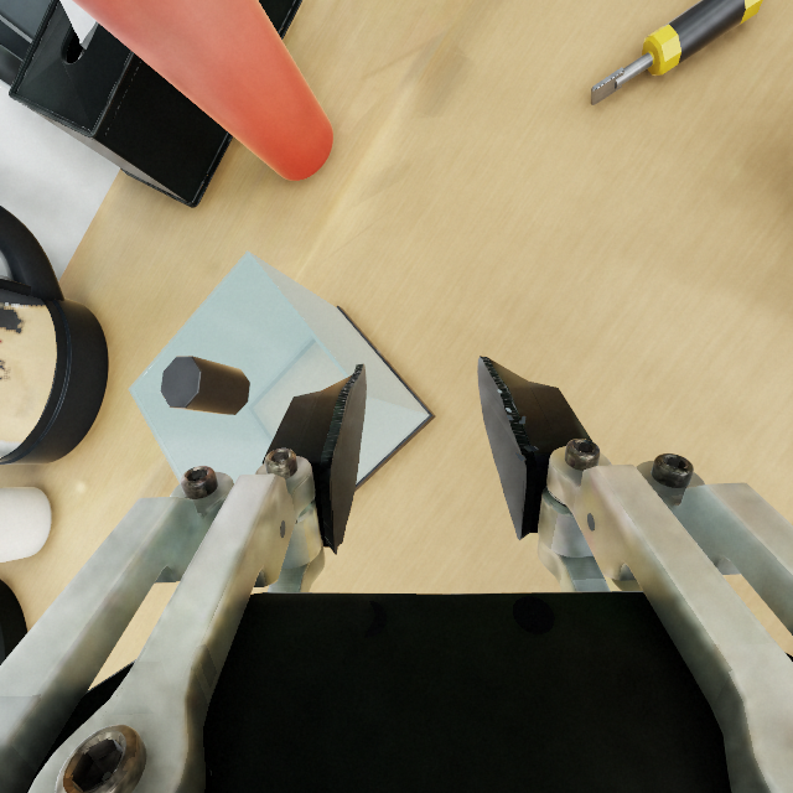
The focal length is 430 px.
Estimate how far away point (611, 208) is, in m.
0.248
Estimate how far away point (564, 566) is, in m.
0.074
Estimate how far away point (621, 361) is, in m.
0.235
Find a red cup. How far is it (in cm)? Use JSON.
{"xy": [227, 66], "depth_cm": 23.7}
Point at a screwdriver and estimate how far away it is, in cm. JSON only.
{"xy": [704, 13], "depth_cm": 22.4}
